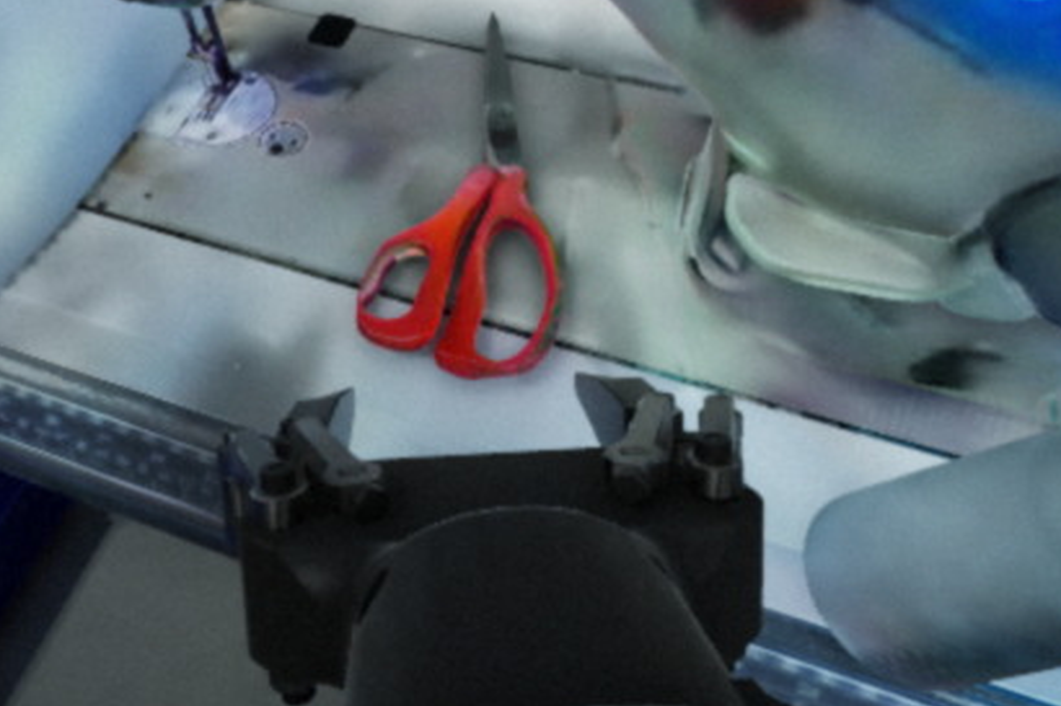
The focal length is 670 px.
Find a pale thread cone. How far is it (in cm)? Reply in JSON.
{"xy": [1059, 565], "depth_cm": 15.1}
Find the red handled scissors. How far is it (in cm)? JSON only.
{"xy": [505, 156], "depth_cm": 34.1}
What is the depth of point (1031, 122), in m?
0.165
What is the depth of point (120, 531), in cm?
69.8
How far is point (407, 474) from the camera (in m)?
0.134
